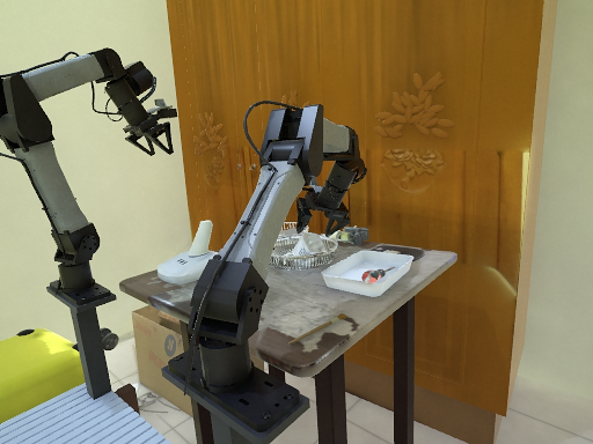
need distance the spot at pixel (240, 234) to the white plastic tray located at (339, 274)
Approx. 44.1 centimeters.
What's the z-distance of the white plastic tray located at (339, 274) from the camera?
Approx. 87.6 centimeters.
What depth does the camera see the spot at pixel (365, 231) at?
Approx. 114.9 centimeters.
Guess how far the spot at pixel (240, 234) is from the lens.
Approx. 48.9 centimeters.
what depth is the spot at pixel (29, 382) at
Approx. 89.7 centimeters.
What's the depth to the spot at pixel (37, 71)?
Approx. 73.1 centimeters.
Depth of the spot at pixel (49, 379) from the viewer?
Approx. 92.9 centimeters.
